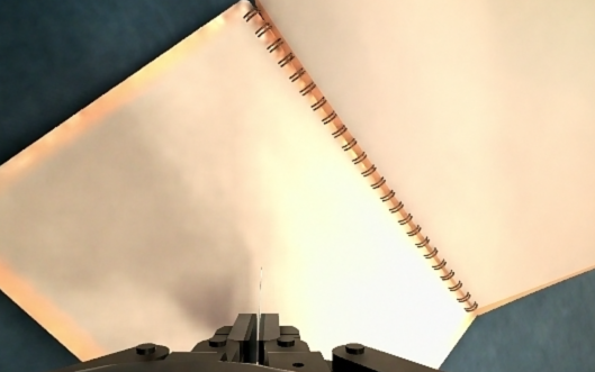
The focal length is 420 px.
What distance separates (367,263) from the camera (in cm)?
20.9

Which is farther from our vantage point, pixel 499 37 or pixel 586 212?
pixel 586 212

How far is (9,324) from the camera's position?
0.15 m

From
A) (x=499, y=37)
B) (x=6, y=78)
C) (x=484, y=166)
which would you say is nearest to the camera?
(x=6, y=78)

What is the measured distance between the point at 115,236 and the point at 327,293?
0.10 meters

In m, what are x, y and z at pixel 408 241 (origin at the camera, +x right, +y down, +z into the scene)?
(0.058, 0.029, 0.221)

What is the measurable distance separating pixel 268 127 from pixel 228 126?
18 mm

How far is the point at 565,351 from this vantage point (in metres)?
0.29

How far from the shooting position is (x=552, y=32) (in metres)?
0.17

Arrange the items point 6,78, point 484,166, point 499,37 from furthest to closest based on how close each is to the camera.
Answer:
point 484,166 → point 499,37 → point 6,78

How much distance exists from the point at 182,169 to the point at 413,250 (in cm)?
12.6

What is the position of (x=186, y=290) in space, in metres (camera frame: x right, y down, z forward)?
(-0.045, 0.042, 0.167)

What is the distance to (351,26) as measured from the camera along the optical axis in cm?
18.1

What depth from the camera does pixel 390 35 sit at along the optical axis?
180 mm

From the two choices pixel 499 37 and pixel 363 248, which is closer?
pixel 499 37

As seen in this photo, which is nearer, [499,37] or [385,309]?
[499,37]

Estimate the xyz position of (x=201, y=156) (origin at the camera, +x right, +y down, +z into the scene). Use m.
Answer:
(-0.040, -0.012, 0.173)

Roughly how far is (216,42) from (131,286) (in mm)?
106

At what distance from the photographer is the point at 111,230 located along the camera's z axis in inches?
6.11

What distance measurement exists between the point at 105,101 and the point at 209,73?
0.04 m

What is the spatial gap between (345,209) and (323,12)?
90mm

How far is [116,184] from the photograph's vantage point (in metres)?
0.16

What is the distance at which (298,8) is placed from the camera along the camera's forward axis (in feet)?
0.59
